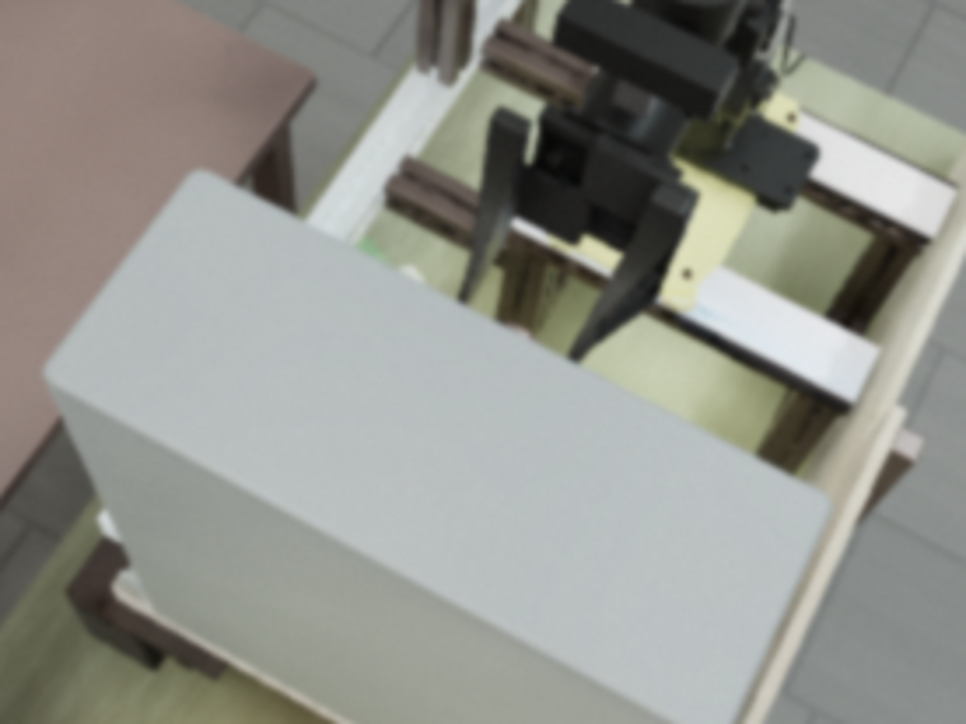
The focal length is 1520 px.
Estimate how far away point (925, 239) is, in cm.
129.0
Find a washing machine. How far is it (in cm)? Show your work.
Pixel: (295, 396)
Edge pixels: (67, 334), (744, 695)
Apparent size = √((744 − 67)² + (695 − 334)²) = 767 px
Actual size ≈ 37.5 cm
Depth = focal length × actual size / apparent size = 1520 × 37.5 / 767 = 74.3 cm
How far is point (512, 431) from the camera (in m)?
0.76
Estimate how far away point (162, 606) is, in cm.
111.3
